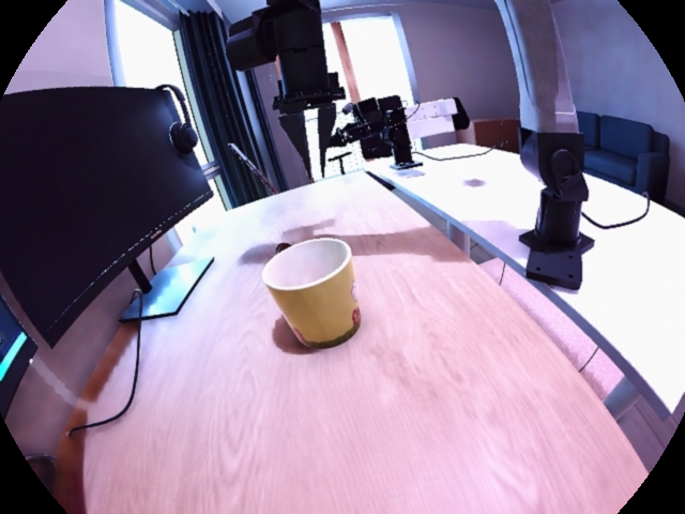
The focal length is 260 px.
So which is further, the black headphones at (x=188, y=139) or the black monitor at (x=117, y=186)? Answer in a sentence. I think the black headphones.
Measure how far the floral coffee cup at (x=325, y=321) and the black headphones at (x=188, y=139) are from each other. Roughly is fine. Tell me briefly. Around 53 centimetres.
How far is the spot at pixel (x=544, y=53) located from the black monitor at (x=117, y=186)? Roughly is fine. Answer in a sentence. My estimate is 59 centimetres.
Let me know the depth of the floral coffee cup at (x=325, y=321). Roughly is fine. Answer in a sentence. It's 21 centimetres away.
